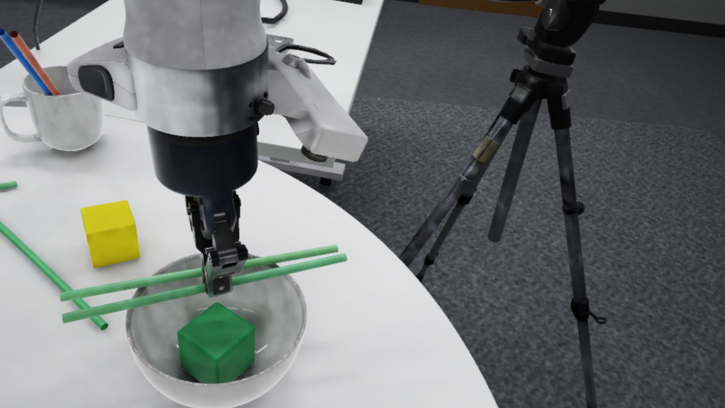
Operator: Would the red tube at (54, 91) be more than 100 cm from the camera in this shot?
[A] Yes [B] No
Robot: B
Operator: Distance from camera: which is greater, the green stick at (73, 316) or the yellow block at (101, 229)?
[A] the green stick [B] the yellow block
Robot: B
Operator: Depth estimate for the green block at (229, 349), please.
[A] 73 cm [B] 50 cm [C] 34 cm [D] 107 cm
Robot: B
